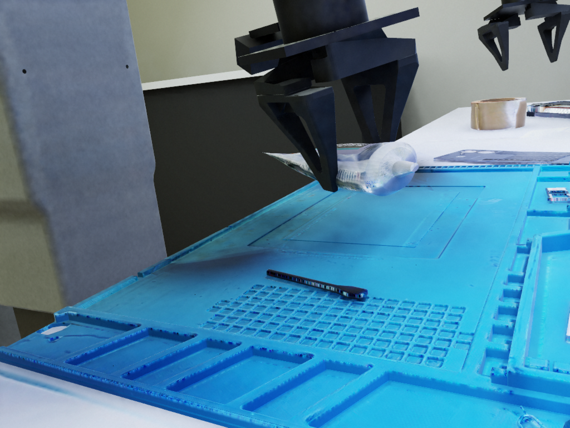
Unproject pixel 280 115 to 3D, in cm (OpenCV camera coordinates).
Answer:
(-0.3, -6.7, 34.7)

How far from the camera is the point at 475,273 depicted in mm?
280

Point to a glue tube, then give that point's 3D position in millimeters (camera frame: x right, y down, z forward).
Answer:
[372, 162], at (54, -32, 315)

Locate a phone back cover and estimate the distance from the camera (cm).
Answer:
(482, 157), 59.5 cm

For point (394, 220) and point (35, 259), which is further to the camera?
point (35, 259)

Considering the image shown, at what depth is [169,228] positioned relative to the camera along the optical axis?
2.25 meters

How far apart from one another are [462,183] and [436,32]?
1.65 metres

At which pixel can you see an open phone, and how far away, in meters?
(545,107), 0.887 meters

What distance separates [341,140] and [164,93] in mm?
784

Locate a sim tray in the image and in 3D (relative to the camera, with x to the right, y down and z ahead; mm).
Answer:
[549,197], at (205, -13, 396)

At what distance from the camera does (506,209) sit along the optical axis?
1.272 ft

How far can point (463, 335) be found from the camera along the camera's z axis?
221 millimetres

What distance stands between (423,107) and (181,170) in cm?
102.0

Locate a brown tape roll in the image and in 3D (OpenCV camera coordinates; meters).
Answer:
[499,115], at (0.335, -0.154, 0.798)

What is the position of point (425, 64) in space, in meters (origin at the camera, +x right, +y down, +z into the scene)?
(0.548, -0.583, 1.992)

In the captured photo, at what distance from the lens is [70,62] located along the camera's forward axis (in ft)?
1.74

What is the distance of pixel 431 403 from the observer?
17.8cm

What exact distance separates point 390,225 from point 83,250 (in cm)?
34.0

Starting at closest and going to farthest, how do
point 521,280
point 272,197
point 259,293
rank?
1. point 521,280
2. point 259,293
3. point 272,197

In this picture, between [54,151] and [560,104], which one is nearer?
[54,151]

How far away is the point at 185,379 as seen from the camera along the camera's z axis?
0.669ft

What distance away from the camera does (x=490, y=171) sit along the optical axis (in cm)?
51.8
